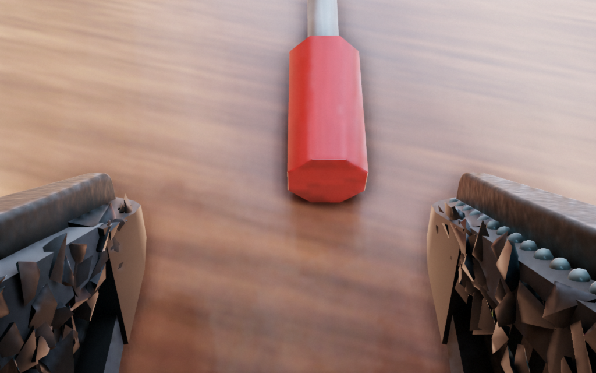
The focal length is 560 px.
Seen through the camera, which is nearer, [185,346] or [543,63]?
[185,346]

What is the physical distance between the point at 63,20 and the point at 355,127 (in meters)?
0.074

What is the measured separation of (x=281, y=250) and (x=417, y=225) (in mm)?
24

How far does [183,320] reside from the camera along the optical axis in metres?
0.086

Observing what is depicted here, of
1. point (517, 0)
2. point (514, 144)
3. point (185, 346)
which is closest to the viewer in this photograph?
point (185, 346)

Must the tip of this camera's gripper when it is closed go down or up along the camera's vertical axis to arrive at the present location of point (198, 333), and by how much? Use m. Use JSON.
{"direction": "down", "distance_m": 0.018}

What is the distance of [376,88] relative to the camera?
0.370 feet

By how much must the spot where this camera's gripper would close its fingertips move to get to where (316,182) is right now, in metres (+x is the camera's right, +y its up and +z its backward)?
(0.005, 0.005, -0.017)

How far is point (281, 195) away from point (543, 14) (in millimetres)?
75

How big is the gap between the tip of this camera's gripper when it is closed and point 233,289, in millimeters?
21

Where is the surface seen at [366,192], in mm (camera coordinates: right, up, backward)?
(12, -1, -99)

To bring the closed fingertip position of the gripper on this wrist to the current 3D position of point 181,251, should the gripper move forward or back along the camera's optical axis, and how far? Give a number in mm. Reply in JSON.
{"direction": "forward", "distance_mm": 18}

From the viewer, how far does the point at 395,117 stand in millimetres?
109

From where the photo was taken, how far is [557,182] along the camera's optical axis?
0.329ft

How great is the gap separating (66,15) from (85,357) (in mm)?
90

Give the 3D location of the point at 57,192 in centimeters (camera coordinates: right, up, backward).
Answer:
(-2.4, -0.1, -5.6)

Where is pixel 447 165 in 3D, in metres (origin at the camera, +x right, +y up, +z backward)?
(0.027, 0.004, -0.102)

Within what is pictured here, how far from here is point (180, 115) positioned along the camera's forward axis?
109mm

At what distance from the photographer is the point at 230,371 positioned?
0.270 ft

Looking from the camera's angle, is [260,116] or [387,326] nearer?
[387,326]

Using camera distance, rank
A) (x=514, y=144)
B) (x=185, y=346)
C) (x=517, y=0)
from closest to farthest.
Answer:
(x=185, y=346)
(x=514, y=144)
(x=517, y=0)

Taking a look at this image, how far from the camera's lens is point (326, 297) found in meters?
0.088

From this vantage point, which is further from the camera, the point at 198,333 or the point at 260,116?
the point at 260,116

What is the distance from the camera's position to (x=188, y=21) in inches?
4.87

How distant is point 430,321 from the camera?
0.086 m

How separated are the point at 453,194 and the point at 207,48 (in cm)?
6.0

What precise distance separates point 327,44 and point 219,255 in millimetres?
42
